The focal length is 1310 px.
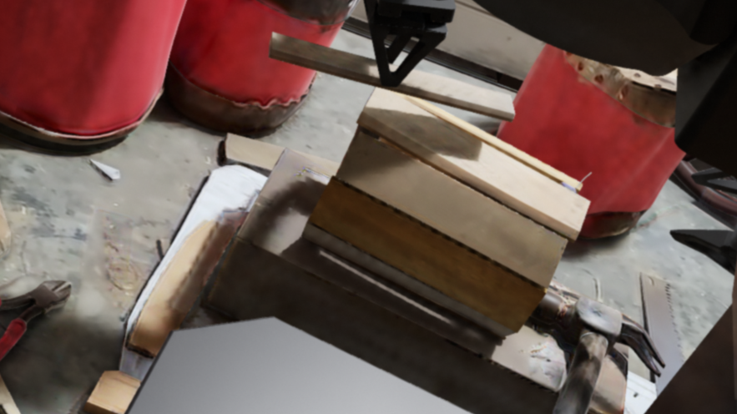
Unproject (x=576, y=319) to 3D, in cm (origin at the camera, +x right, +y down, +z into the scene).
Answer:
(20.9, 11.3, 132.6)

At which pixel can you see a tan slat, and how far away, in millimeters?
(178,300), 1295 millimeters

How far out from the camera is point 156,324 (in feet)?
4.13

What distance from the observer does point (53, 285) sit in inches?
49.09

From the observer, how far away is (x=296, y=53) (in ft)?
3.73

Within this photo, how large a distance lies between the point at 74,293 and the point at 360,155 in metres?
0.31

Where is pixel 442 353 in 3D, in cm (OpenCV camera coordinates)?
(7.3, 14.3, 128.4)

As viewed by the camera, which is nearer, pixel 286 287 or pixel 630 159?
pixel 286 287

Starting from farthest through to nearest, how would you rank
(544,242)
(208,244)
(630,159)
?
(630,159) → (208,244) → (544,242)

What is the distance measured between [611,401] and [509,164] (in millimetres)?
270

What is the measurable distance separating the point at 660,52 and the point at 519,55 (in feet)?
4.39

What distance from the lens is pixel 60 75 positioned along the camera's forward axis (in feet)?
4.41

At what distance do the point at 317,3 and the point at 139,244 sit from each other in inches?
13.28

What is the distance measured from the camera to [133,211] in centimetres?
138.7

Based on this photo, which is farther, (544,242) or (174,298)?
(174,298)

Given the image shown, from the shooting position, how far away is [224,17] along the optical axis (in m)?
1.47

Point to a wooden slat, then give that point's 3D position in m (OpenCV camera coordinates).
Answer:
(327,64), at (-0.036, -0.124, 1.140)

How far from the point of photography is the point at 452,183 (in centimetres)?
119.1

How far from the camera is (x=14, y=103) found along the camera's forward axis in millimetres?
1372
